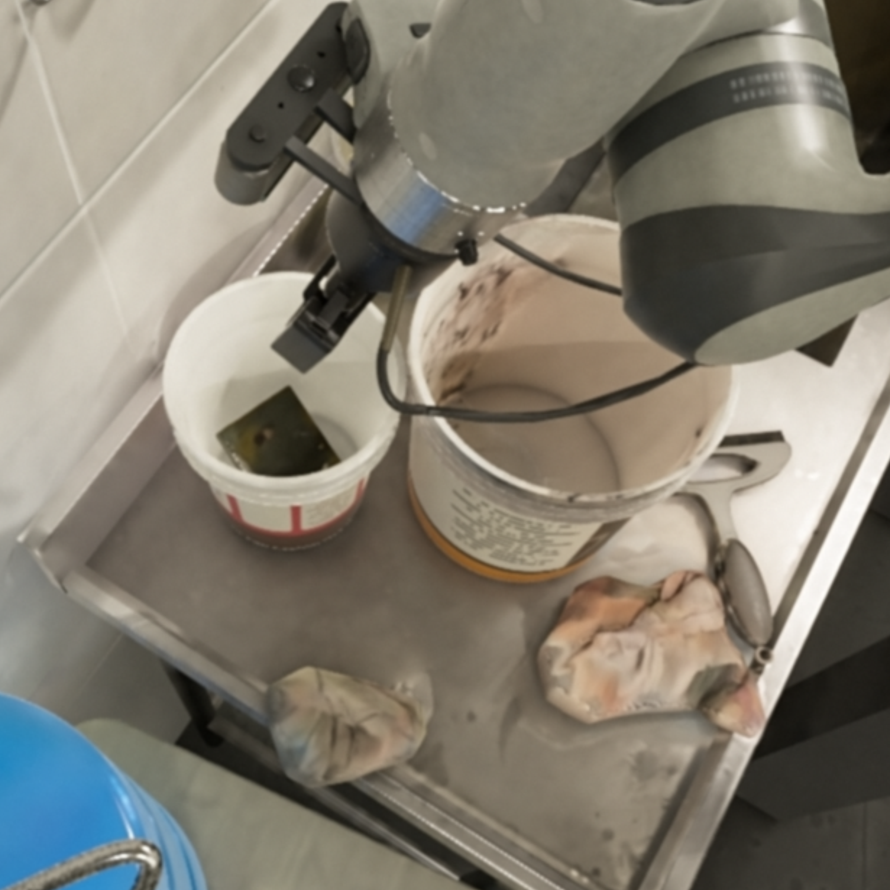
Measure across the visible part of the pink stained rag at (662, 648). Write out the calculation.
Physical size ≈ 16.7 cm
Opposite edges: (548, 637), (742, 656)
Apparent size = √((742 − 548)² + (656 − 637)²) = 195 px
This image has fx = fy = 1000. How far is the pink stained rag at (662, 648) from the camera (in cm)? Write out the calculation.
Distance = focal length × physical size / apparent size = 1000 × 16.7 / 195 = 85.6 cm
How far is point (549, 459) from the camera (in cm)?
92.6
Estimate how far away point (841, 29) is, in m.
1.300
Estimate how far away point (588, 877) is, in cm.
79.1
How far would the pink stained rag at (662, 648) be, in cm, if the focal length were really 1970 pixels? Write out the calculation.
Distance = focal length × physical size / apparent size = 1970 × 16.7 / 195 = 168.7 cm
